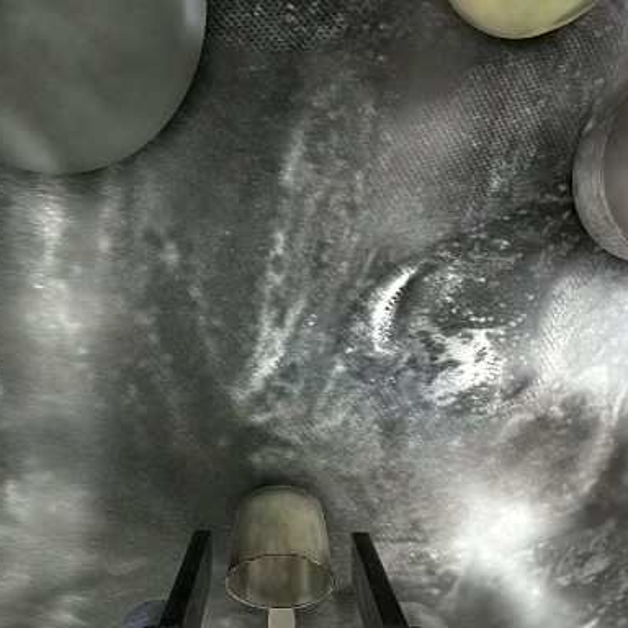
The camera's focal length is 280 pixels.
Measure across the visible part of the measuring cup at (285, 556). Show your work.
Physical size ≈ 3.8 cm
Edges: (228, 556), (329, 556)
Size in pixels = 329 − 228 = 101 px
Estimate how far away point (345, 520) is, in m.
0.137
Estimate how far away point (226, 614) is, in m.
0.147
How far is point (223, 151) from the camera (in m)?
0.109
